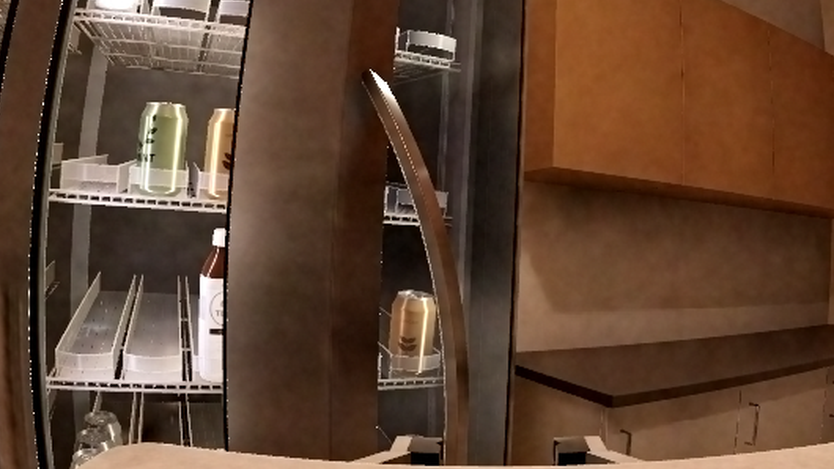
Verify: TCP axis passes within 5 cm of pixel (408, 173). Answer yes or no. no
Determine how far the end effector tips are from pixel (378, 203). roughly 13.0 cm
Work out where to send the fingers, relative to themselves, to reach pixel (304, 455). 7.5 cm to the left, 1.5 cm down and 3.4 cm forward in the hand's frame.
how far in front of the tool tip is pixel (408, 173), along the approach 4.9 cm forward.
